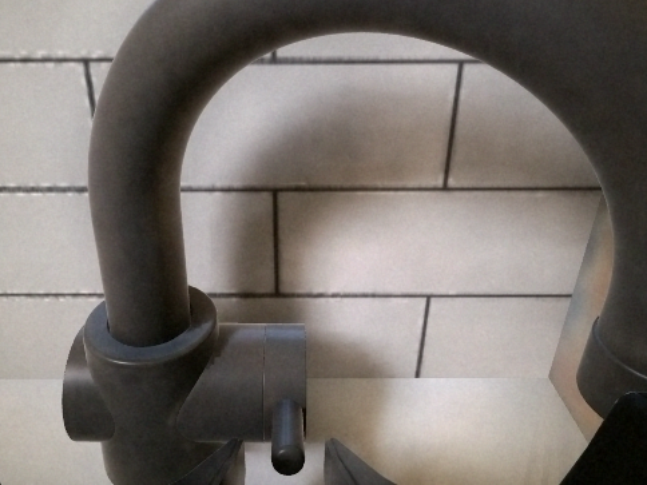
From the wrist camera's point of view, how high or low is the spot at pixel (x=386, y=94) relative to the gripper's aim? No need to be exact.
Up by 7 cm.
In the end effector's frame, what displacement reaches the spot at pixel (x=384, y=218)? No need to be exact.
Right by 3 cm, up by 3 cm and forward by 6 cm.
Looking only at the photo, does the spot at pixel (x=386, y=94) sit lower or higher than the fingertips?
Higher.
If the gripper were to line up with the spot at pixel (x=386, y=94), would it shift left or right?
Right.
